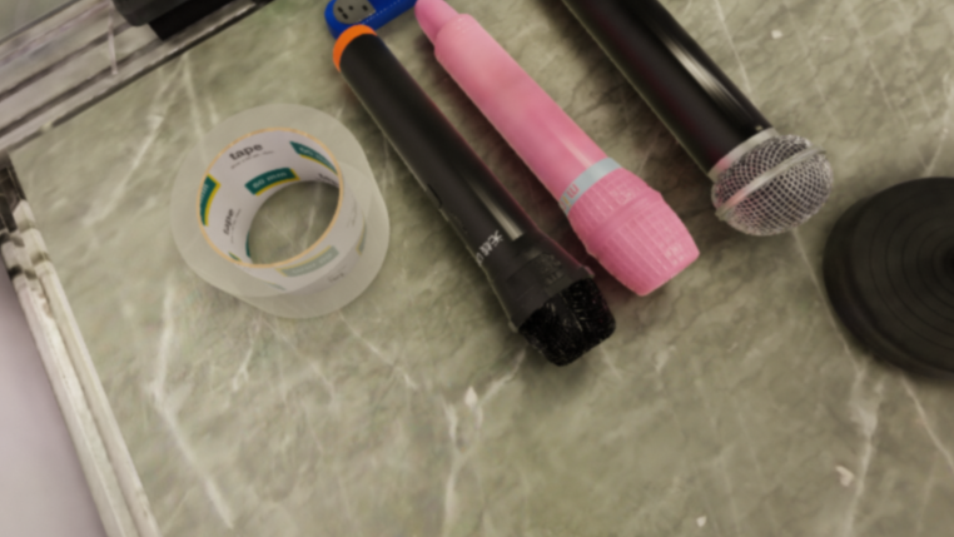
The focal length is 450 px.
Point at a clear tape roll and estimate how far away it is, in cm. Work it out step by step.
Position in the image: (342, 267)
Opposite edges: (185, 157), (384, 256)
Size in pixels = √((384 − 185)² + (256 − 157)²) = 222 px
Real size ≈ 12.0 cm
Distance from the camera = focal length × real size / size in pixels = 450 × 12.0 / 222 = 24.3 cm
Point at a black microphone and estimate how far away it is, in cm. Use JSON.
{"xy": [715, 124], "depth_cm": 23.5}
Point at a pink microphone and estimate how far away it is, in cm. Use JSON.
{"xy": [657, 234], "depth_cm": 21.9}
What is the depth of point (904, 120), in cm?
26.5
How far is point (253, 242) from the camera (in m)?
0.290
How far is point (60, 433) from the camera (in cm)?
31.2
